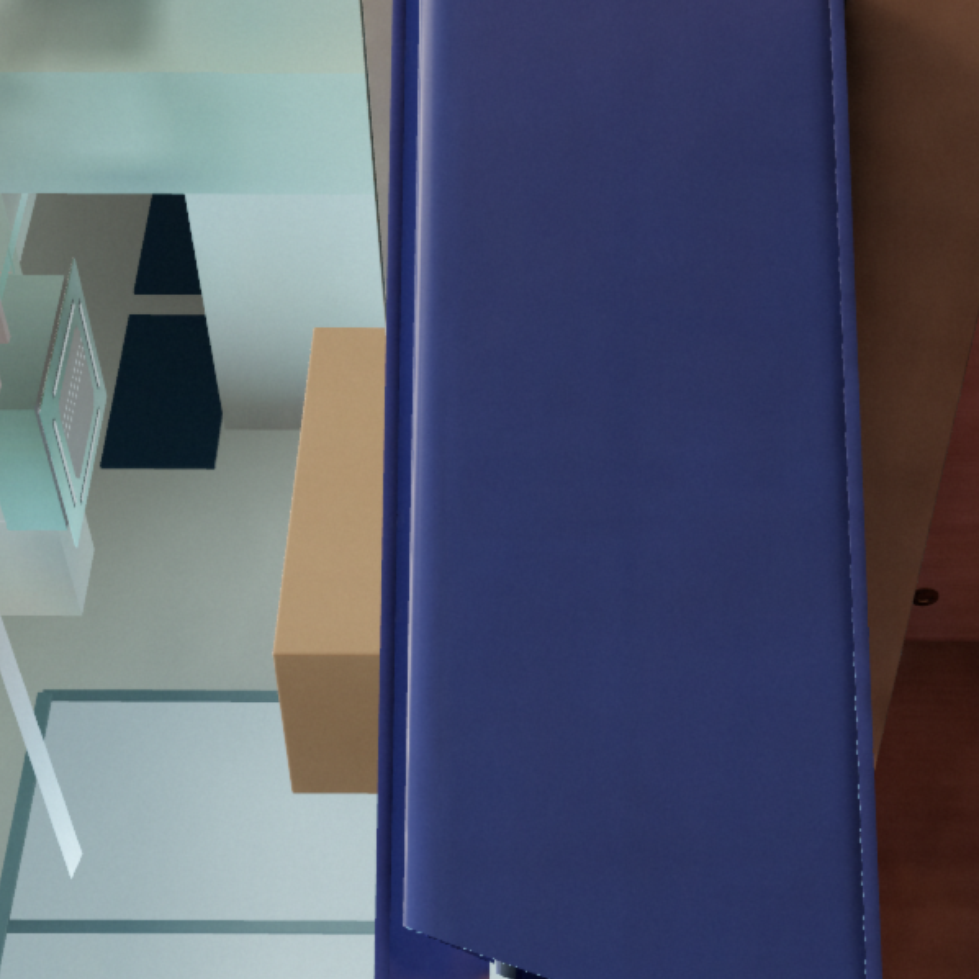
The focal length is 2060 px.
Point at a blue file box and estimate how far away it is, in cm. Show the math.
Location: (562, 28)
Edge pixels: (385, 387), (859, 387)
Apparent size = 859 - 385 = 474 px
Actual size ≈ 3.8 cm
Distance = focal length × actual size / apparent size = 2060 × 3.8 / 474 = 16.5 cm
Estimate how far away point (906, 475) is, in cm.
22.5
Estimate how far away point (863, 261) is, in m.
0.201
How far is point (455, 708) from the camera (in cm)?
15.6
